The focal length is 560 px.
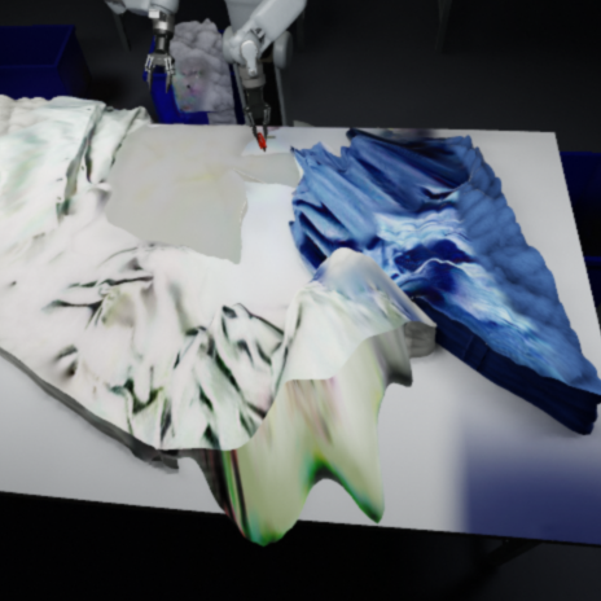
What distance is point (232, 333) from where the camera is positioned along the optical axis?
5.204ft

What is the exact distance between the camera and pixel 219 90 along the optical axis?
3.148 m

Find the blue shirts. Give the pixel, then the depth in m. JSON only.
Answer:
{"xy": [540, 358], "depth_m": 1.388}

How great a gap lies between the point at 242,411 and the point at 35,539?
4.304 feet

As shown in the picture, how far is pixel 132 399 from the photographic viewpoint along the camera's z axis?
150.0cm

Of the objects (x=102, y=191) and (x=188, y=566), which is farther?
(x=188, y=566)

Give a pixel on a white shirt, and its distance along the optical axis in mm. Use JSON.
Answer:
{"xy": [206, 165], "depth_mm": 1979}

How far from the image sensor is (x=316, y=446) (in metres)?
1.282

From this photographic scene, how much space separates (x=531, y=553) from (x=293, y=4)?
2063mm

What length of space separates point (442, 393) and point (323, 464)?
0.429 meters

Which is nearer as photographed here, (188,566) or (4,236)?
(4,236)

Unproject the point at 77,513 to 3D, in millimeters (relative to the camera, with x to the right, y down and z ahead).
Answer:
(-901, 859, 2204)

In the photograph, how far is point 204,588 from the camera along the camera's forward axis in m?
2.044

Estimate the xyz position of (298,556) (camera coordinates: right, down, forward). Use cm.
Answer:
(-0.7, 97.3, 210.0)

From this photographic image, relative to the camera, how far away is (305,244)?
1795mm

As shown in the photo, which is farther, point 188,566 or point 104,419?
point 188,566

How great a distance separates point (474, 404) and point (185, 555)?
1.295m

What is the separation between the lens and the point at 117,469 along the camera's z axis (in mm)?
1425

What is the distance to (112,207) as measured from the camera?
1909 mm
